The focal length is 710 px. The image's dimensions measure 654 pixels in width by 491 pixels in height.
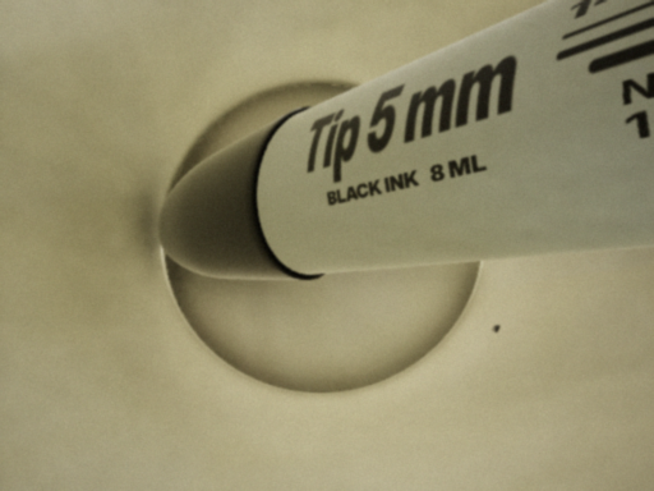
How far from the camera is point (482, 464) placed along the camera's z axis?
0.062 m

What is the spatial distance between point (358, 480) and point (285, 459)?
1.2cm

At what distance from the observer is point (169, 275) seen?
13.5 centimetres

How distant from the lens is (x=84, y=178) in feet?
0.344

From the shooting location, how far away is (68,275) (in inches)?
3.69

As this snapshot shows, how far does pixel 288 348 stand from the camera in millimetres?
133

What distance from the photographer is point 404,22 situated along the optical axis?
11.6 cm

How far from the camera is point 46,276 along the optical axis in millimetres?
88

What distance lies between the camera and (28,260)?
0.085 meters

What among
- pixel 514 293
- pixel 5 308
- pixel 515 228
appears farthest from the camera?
pixel 514 293

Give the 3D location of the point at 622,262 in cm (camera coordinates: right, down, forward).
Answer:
(3.2, 0.2, 7.8)

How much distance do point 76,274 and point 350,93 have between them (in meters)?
0.046

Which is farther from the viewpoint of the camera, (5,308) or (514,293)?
(514,293)

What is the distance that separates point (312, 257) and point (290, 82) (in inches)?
2.65

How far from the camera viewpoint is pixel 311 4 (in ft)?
0.383

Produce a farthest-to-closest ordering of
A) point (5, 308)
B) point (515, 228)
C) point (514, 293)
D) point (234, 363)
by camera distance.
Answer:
point (234, 363), point (514, 293), point (5, 308), point (515, 228)

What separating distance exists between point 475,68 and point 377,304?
0.082 metres

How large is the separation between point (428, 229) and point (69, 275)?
0.054m

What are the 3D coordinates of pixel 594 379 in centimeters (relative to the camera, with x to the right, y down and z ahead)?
(2.5, 1.2, 6.5)

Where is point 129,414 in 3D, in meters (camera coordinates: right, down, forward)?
(-0.021, 0.018, 0.077)

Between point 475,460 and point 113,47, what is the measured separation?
0.246 ft

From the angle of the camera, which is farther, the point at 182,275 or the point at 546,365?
the point at 182,275

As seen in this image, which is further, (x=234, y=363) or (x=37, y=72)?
(x=234, y=363)
